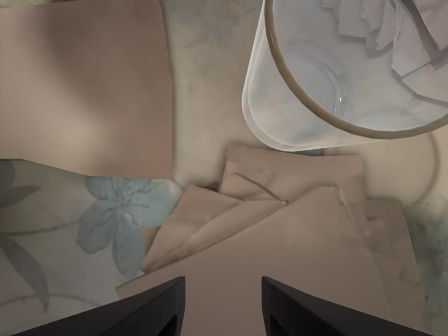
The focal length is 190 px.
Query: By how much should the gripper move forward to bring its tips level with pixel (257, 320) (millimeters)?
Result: Along the tool axis, pixel (257, 320) sits beyond the tool tip by 66 millimeters.
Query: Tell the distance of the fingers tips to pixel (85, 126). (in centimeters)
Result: From the end effector fingertips to pixel (85, 126) it is 15.8 centimeters.
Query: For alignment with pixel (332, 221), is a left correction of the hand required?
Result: no
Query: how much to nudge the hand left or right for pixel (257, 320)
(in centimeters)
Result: The horizontal offset in the image from the tool tip to pixel (257, 320) is 2.6 centimeters to the right.
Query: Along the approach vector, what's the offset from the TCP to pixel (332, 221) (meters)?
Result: To be level with pixel (332, 221), the gripper must still advance 0.066 meters.
